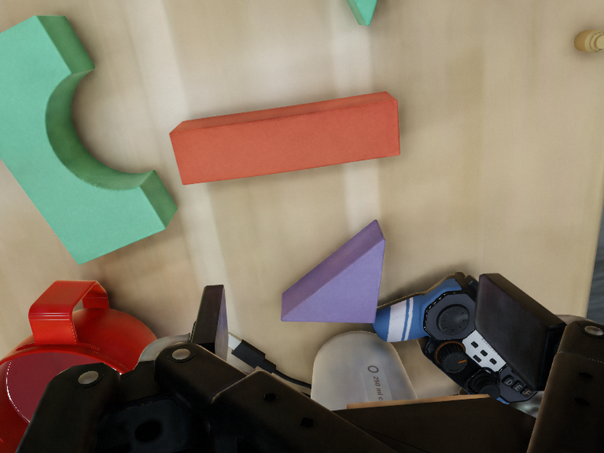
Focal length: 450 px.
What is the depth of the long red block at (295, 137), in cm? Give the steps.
Real size ≈ 14.8 cm
Edge pixels: (174, 155), (398, 122)
Size in pixels = √((398 - 174)² + (155 - 122)²) = 226 px
Depth = focal length × real size / size in pixels = 450 × 14.8 / 226 = 29.5 cm
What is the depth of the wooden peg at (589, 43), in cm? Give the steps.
Real size ≈ 1.5 cm
Edge pixels: (589, 29), (589, 52)
Size in pixels = 52 - 29 = 23 px
Depth = focal length × real size / size in pixels = 450 × 1.5 / 23 = 29.3 cm
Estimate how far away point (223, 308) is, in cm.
14.0
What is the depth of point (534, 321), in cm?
12.5
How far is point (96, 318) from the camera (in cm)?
36.4
